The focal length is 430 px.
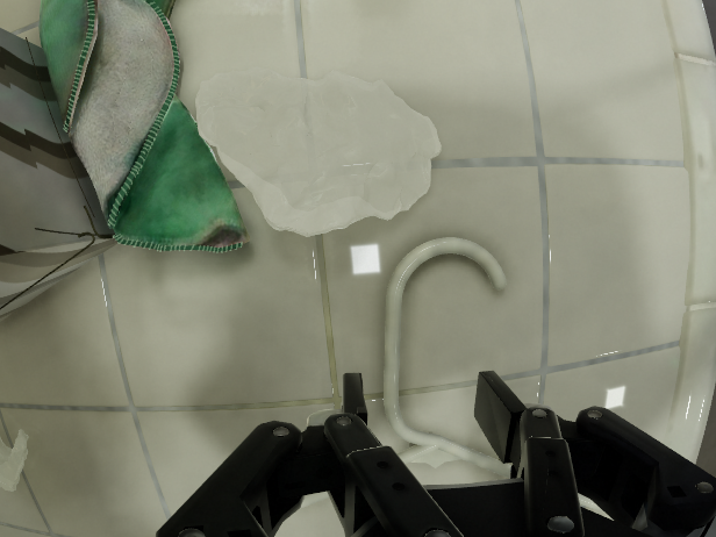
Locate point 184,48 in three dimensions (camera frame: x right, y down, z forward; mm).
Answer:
(-82, -108, 177)

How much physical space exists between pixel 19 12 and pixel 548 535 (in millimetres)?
325

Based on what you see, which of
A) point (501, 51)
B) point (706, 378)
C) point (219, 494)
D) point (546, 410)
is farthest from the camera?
point (706, 378)

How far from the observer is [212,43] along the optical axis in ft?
0.583

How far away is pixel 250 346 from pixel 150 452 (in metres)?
0.092

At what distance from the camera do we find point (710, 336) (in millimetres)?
216

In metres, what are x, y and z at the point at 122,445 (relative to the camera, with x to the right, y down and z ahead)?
(-0.134, 0.100, 0.204)

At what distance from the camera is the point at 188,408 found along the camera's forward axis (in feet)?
0.668

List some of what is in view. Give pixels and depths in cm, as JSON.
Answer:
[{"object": "white hanger", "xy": [425, 451], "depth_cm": 20.7}]

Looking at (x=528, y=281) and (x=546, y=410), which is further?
(x=528, y=281)

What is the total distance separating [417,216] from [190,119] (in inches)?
4.56

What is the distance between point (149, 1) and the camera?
0.504ft

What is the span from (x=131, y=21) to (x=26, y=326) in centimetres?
17.3

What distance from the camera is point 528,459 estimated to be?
9.4cm

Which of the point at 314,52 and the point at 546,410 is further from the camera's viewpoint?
the point at 314,52

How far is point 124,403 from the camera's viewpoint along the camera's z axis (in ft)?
0.659

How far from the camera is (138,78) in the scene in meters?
0.165

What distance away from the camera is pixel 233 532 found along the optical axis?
73 mm
